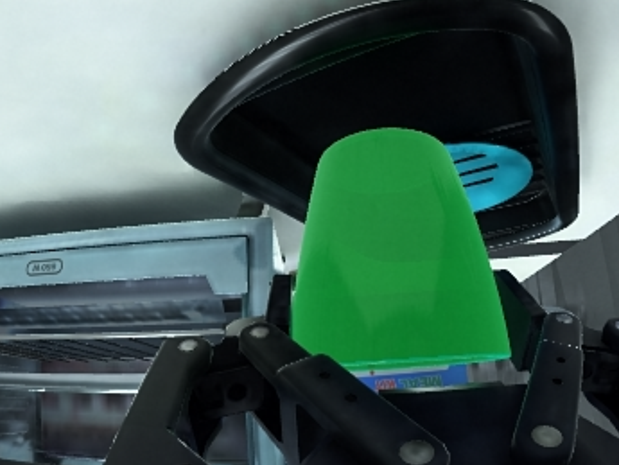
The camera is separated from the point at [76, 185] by twenty-five centimetres.
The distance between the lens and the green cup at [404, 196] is fourteen centimetres.
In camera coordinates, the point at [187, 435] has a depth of nine centimetres.
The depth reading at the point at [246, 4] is fourteen centimetres.
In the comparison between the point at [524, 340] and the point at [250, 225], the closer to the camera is the point at [524, 340].
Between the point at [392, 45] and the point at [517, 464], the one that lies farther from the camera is the point at [392, 45].
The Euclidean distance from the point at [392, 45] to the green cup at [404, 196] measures six centimetres.
